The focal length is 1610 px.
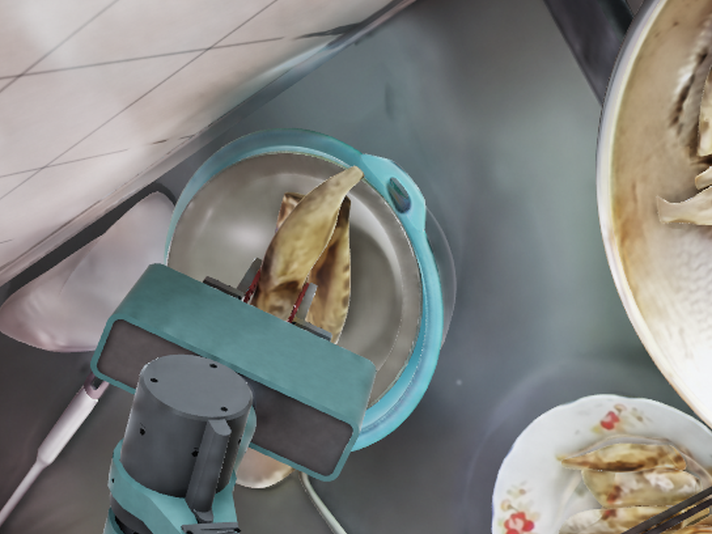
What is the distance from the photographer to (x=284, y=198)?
1.090 metres

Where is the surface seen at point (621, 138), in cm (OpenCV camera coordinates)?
(15.4, -7.5, 93.3)

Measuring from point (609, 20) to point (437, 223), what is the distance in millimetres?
183

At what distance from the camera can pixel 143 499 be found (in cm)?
74.2

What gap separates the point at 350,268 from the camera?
1.082 metres

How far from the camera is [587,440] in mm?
1059

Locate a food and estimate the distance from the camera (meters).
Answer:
(280, 267), 1.020 meters

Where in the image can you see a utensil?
(81, 409)

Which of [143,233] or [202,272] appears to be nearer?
[202,272]

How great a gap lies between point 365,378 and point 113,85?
8.84 inches

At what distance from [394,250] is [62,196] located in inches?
10.50

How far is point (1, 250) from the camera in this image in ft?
4.064

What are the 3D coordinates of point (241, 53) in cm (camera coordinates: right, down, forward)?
(-7.1, -13.3, 100.0)

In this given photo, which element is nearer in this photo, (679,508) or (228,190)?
(679,508)

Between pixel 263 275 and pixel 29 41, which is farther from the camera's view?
pixel 263 275

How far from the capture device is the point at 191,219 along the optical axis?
1.100 metres

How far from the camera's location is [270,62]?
1062 millimetres

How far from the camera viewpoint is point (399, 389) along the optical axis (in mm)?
1109

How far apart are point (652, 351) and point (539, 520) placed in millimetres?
202
